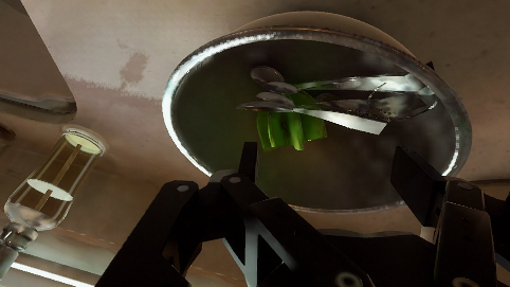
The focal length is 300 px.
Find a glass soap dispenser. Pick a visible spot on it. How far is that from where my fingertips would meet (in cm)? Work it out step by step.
Where the fingertips would meet: at (321, 155), depth ≈ 16.7 cm
Glass soap dispenser: at (37, 203), depth ≈ 36.9 cm
Forward = object depth - fingertip depth = 36.9 - 16.7 = 20.2 cm
Right of the fingertips ≈ -29.9 cm
Down from the fingertips ≈ 8.2 cm
Total distance = √(forward² + right² + down²) = √(20.2² + (-29.9)² + 8.2²) = 37.0 cm
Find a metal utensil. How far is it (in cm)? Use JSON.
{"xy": [384, 83], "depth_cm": 18.4}
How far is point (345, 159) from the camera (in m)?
0.284
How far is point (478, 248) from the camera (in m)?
0.077
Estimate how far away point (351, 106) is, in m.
0.214
